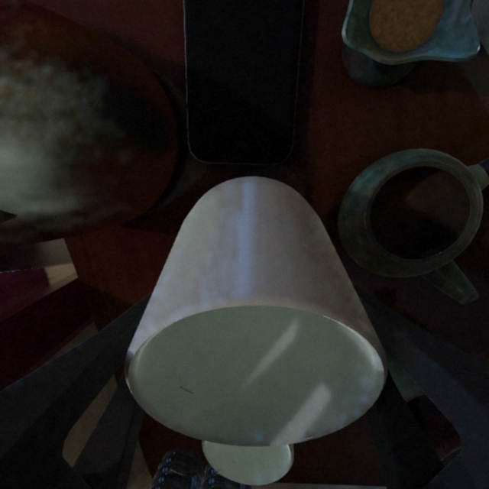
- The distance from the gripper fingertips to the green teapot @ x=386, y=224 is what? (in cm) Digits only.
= 17.8
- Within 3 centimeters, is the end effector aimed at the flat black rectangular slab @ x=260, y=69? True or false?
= False
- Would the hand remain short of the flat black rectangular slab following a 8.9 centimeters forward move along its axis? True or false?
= True
